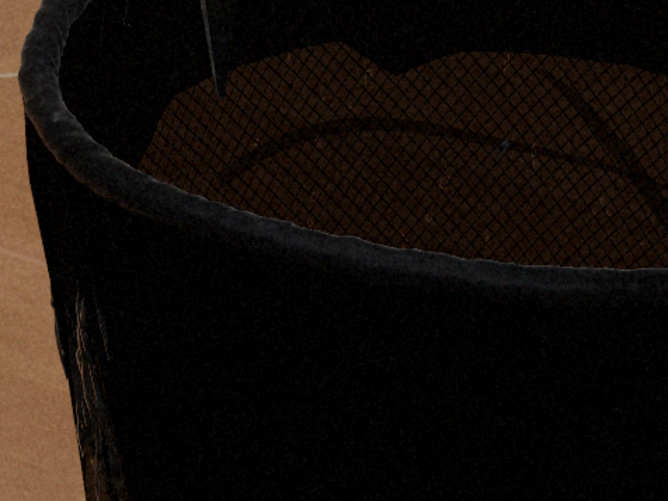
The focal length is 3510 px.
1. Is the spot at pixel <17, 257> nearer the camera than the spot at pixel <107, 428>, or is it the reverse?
spot at pixel <107, 428>
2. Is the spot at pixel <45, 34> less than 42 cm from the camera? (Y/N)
N
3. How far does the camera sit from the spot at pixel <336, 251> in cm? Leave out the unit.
74.2
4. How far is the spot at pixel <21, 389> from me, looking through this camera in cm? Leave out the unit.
118.0
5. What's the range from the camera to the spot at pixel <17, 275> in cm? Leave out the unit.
124.3
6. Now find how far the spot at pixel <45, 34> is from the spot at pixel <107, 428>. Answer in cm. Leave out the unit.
9.6
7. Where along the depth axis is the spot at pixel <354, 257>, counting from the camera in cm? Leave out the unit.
74.1
